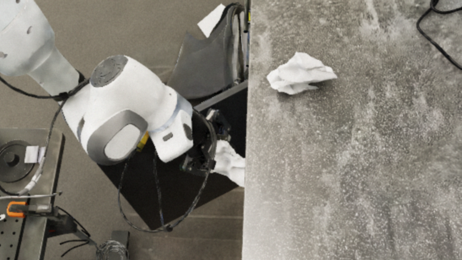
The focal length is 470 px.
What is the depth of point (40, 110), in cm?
206.1
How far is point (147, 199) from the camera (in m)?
1.44
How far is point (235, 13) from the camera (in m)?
1.89
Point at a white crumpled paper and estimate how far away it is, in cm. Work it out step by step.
Pixel: (295, 74)
Edge pixels: (274, 88), (321, 62)
Span in pixels = √((321 - 274)² + (88 - 62)²) = 54 px
Real span ≈ 10.0 cm
Depth = focal length × real span / span in pixels = 470 × 10.0 / 54 = 87.0 cm
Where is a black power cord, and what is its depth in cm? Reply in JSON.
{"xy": [453, 10], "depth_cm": 94.7}
